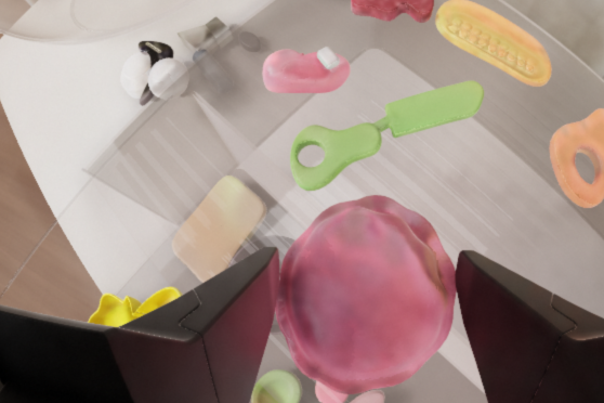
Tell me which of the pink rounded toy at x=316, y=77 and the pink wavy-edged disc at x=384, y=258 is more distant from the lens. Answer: the pink rounded toy
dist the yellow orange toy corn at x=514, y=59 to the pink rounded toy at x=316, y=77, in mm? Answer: 101 millimeters
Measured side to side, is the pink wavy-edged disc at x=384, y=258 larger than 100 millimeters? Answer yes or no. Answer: no
